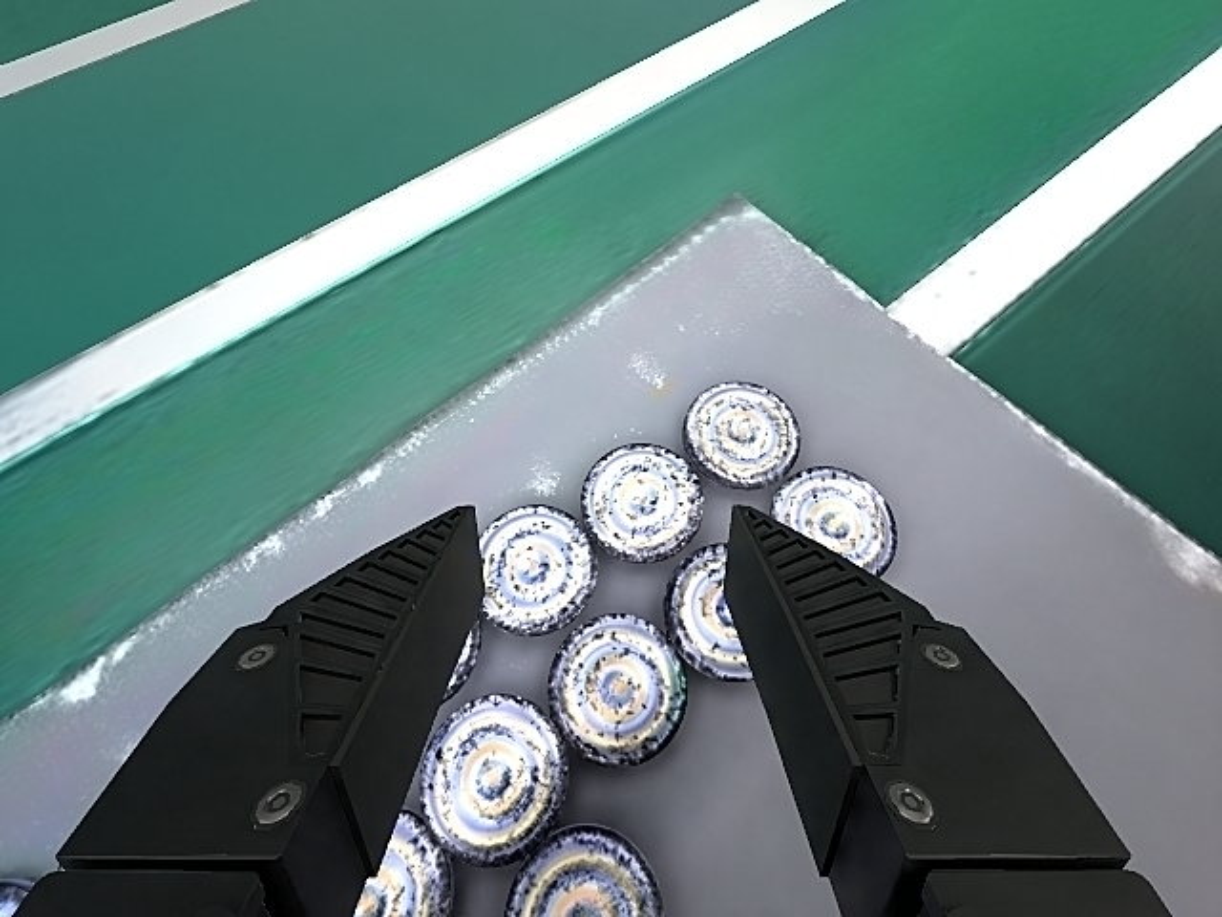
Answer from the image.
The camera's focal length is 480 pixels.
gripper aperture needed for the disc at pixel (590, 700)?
4.7 cm.
